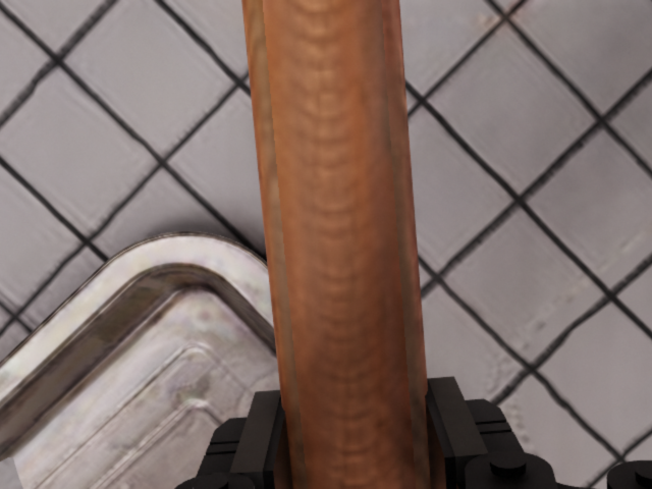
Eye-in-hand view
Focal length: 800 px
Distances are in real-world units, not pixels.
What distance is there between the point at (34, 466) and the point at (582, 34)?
242 millimeters.
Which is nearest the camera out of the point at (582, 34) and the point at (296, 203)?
The point at (296, 203).
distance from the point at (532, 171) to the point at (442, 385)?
141 millimeters.
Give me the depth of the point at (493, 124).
266 millimeters.
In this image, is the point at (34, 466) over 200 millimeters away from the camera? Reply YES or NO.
YES.
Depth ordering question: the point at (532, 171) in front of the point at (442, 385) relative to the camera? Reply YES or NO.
NO.
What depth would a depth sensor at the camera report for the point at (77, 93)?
268 millimeters.
